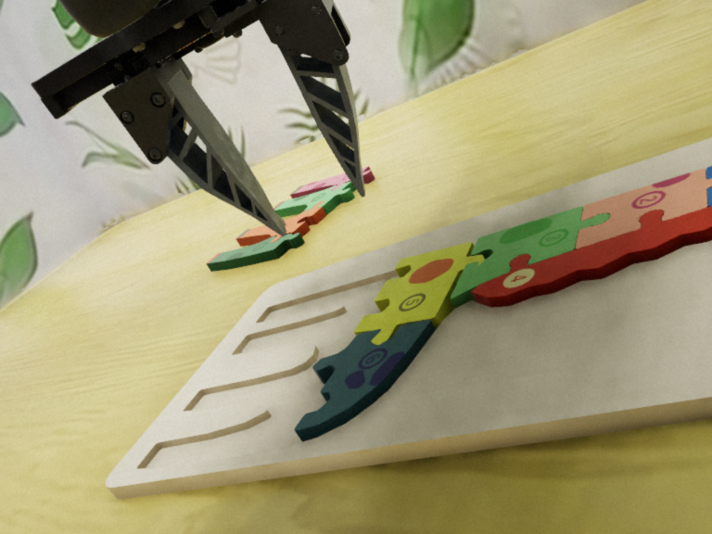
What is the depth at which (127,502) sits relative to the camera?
243 mm

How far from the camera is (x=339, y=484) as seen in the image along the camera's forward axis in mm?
191

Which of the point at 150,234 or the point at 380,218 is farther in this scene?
the point at 150,234

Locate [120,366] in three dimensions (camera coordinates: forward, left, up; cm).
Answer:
(37.8, 12.4, -5.3)

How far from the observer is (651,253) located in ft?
0.65

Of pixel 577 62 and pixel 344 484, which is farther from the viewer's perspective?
pixel 577 62

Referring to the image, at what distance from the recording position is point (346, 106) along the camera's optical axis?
278 millimetres

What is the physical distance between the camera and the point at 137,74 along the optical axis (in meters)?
0.27

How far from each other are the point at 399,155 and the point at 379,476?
0.32 m

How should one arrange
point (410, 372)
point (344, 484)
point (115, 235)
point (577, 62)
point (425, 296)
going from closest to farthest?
1. point (344, 484)
2. point (410, 372)
3. point (425, 296)
4. point (577, 62)
5. point (115, 235)

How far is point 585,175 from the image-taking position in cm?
29.0

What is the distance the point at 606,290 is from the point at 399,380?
0.06m

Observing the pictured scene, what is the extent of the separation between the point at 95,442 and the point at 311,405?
125 millimetres

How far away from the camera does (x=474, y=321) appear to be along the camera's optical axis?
0.22 m

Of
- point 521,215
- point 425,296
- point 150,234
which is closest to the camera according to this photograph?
point 425,296

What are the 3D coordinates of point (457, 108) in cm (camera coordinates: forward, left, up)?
(50.8, -7.2, 11.2)

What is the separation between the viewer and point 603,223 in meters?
0.22

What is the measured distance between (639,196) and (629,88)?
0.15m

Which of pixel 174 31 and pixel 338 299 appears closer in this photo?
pixel 174 31

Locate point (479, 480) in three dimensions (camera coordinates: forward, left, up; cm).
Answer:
(16.6, -2.9, -5.0)

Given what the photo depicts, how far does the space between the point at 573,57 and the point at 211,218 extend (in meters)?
0.32

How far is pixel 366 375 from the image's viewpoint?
21.6 cm

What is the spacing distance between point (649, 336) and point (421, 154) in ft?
0.96
